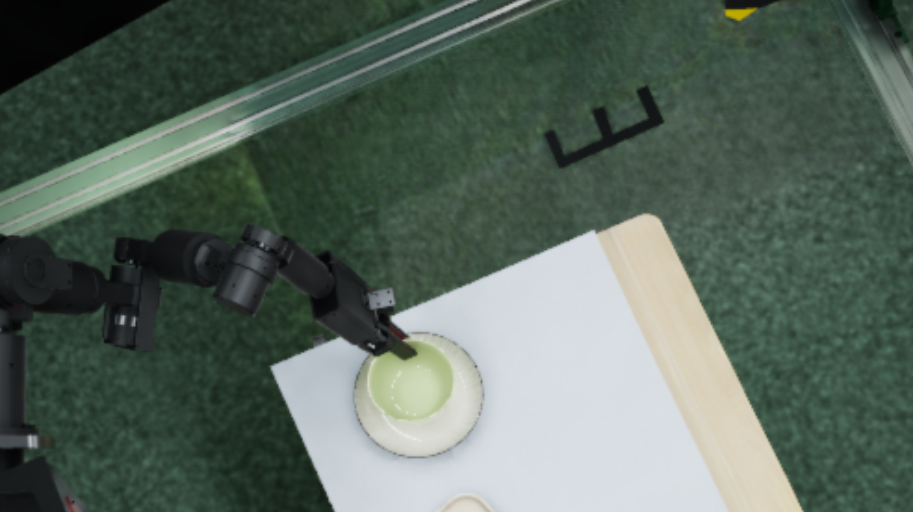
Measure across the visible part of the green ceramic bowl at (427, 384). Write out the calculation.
Physical size ≈ 12.1 cm
Edges: (375, 406), (449, 359)
Size in pixels = sqrt((449 - 375)^2 + (406 - 359)^2) = 88 px
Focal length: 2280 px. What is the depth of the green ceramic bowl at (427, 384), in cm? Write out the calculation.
Distance from the camera = focal length * physical size / size in pixels = 2280 * 12.1 / 88 = 313.5 cm
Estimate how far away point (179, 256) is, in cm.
296.3
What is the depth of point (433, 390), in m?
3.198
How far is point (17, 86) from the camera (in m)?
4.045
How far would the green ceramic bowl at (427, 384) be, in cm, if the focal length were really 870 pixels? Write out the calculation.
Distance from the camera = focal length * physical size / size in pixels = 870 * 12.1 / 88 = 119.6 cm
